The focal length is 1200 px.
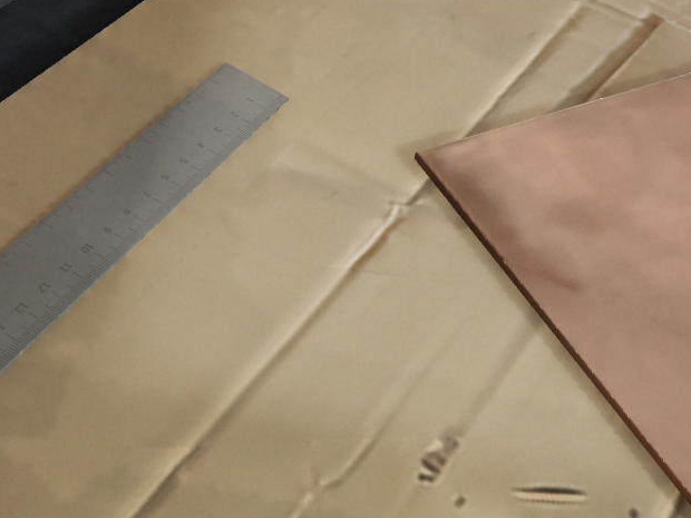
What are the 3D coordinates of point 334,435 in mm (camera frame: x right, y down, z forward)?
(-3, 50, 342)

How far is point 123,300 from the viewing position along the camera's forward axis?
0.364 metres

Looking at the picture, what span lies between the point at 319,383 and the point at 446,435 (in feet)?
0.131

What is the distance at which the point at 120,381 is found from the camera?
344 millimetres

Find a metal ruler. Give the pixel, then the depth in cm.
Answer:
(108,217), 38.3 cm

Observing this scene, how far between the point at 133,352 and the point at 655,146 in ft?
0.679

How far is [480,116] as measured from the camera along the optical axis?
0.442 m

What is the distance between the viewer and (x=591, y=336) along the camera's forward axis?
0.375 m

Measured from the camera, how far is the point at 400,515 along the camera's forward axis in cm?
32.8

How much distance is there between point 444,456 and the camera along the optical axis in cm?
34.3

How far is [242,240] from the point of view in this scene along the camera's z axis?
0.386m

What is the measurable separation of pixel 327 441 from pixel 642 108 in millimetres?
194

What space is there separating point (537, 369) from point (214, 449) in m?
0.103

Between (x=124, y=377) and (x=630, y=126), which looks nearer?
(x=124, y=377)

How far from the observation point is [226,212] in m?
0.393

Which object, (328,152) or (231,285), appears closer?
(231,285)

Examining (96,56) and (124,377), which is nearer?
(124,377)

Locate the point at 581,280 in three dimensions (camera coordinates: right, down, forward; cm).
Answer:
(7.6, 0.7, 39.0)
